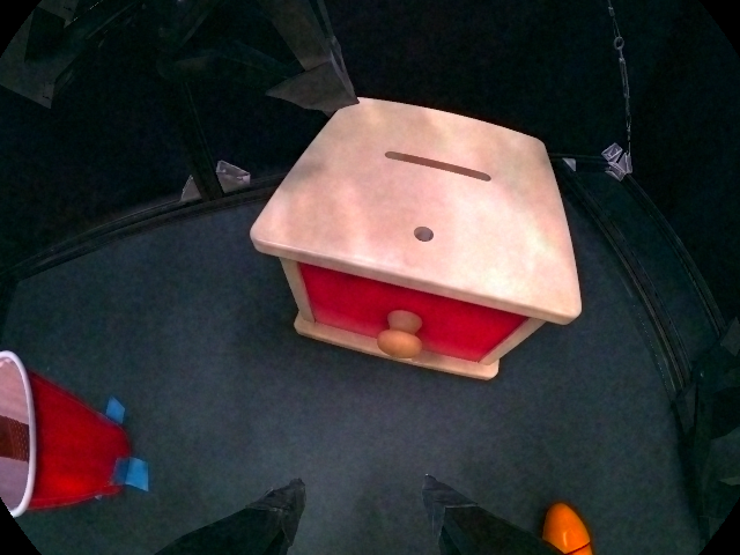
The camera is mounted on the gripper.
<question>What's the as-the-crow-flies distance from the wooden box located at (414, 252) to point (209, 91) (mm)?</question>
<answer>around 224 millimeters</answer>
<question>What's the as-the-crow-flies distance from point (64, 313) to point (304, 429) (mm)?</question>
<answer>around 305 millimeters</answer>
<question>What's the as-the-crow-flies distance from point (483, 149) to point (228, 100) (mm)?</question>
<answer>around 210 millimeters</answer>
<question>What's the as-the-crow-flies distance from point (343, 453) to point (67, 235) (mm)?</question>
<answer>around 419 millimeters</answer>
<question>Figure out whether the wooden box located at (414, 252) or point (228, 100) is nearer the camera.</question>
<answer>the wooden box located at (414, 252)</answer>
